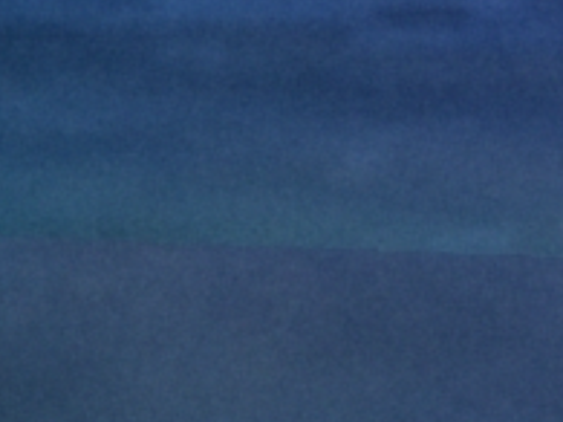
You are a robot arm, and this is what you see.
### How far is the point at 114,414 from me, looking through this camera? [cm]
11.0 centimetres

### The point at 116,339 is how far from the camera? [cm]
10.4 centimetres

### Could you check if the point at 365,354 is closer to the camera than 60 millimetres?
No

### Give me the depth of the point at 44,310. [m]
0.103 metres

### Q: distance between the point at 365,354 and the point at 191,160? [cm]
1.6 centimetres

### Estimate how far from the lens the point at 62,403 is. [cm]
10.9 centimetres

